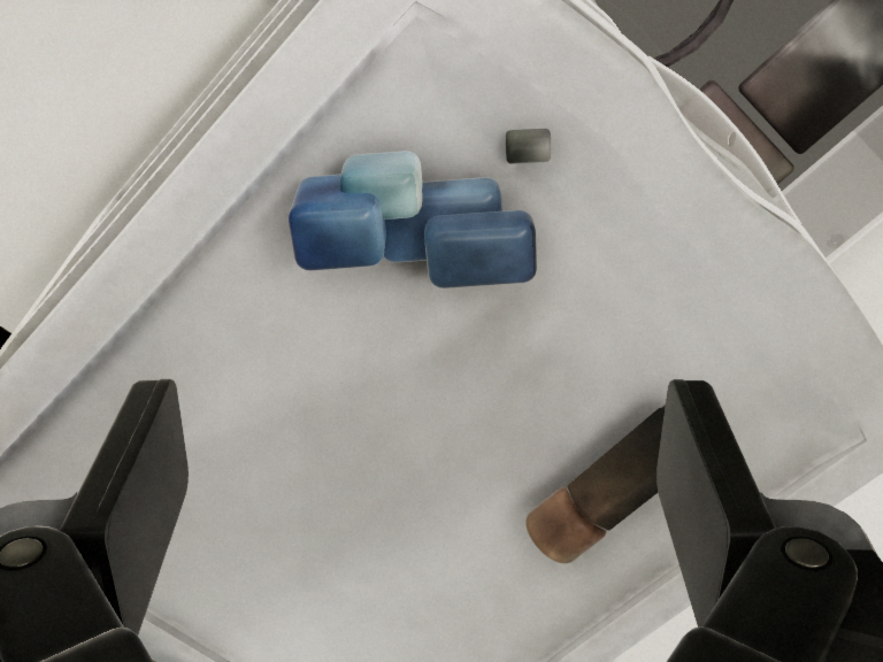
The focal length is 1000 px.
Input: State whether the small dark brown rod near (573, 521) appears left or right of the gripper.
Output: Right
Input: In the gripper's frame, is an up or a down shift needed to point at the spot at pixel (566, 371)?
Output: Down
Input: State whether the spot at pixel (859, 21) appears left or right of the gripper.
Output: Right
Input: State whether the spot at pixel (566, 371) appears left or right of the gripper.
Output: Right
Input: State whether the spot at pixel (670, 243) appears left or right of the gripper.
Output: Right
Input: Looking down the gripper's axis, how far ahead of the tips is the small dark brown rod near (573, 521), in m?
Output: 0.042 metres
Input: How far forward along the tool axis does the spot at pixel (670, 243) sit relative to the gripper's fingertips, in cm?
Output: 5.8 centimetres
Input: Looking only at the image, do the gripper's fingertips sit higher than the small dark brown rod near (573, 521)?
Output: Yes
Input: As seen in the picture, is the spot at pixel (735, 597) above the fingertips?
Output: No
